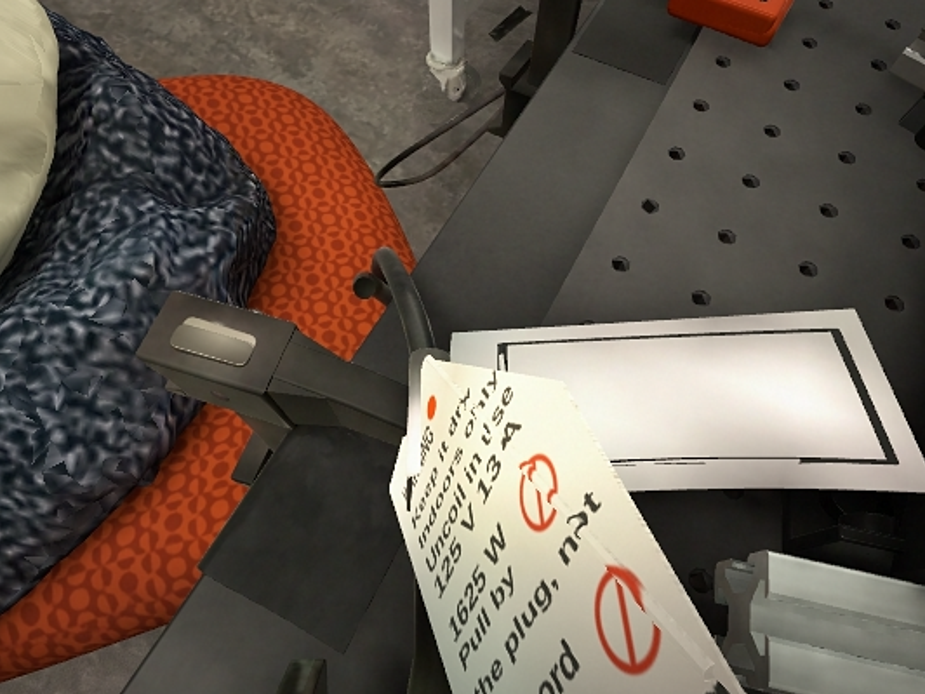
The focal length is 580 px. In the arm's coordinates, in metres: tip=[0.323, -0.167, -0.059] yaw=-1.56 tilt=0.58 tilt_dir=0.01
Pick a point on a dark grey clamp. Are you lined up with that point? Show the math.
Dark grey clamp: pixel (185, 340)
Where the gripper would land: (453, 684)
Offset right in the image ≈ -0.059 m
Offset up in the image ≈ 0.070 m
Image right, in the arm's axes = (cos(yaw), sin(yaw)) = (cos(-1.56), sin(-1.56)) = (0.011, -1.000)
Image up, in the arm's axes = (-sin(yaw), cos(yaw)) = (1.000, 0.011)
Move = offset right · image right + offset up · image up = -0.059 · (0.011, -1.000) + 0.070 · (1.000, 0.011) = (0.069, 0.060) m
Target = tip + move = (0.323, -0.167) + (0.069, 0.060) = (0.392, -0.107) m
Length of the move = √(0.069² + 0.060²) = 0.091 m
Lined up (within 0.02 m)? 0.091 ≥ 0.02, so no
